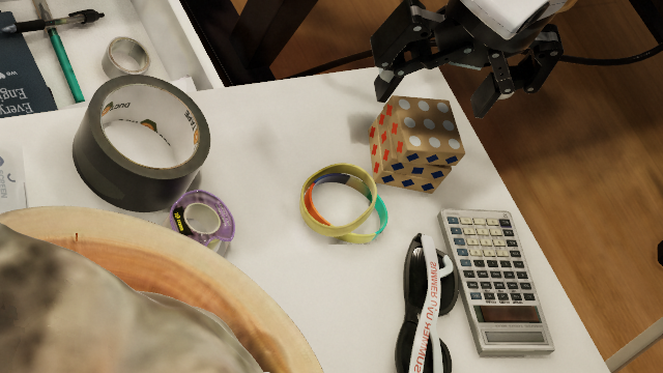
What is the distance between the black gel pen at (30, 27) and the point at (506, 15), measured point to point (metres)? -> 0.61
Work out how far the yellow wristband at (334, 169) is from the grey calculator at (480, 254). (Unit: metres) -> 0.14
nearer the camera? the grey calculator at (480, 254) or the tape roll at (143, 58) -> grey calculator
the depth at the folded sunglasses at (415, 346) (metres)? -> 1.24
